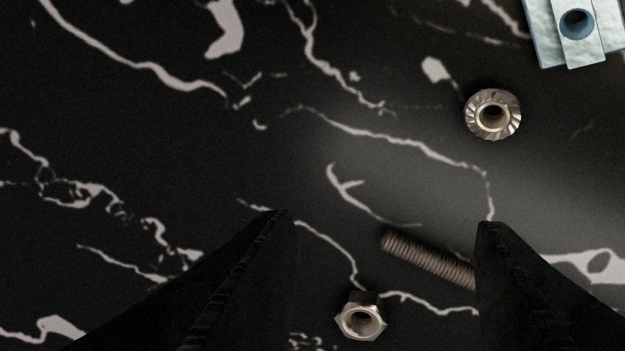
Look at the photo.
[request] How far ahead of the fingertips is the small nut @ [370, 329], measured along the gripper's pointing direction in mm? Tell me briefly.
[reply] 31 millimeters from the fingertips.
[request] How far are the fingers' ends from the screw @ [416, 254] in mm? Answer in a sentence.
[reply] I'd put it at 83 millimeters.
[request] How far does the hand have to reach forward to get level with the spot at pixel [40, 199] in mm? Tell me briefly.
[reply] Roughly 55 millimeters.
[request] quick check: the spot at pixel [40, 199] left or right of the tool tip
Answer in a sentence.
[reply] That's left.
[request] How far sideways must you move the gripper to be aligned with the small nut @ [370, 329] in mm? Answer in a sentence.
[reply] It comes to 3 millimeters left.
